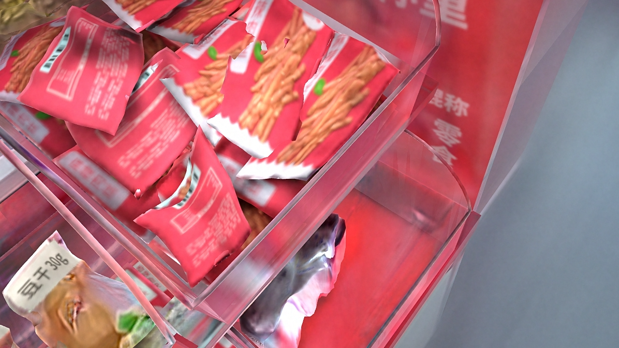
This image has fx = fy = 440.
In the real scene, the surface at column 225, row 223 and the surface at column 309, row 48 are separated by 16 cm, point to point.
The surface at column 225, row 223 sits 28 cm from the camera.
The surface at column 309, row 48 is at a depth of 36 cm.
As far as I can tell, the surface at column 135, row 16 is 34 cm from the camera.
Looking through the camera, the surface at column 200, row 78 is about 34 cm away.
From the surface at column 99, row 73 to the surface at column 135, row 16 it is 6 cm.
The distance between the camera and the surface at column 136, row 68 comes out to 32 cm.
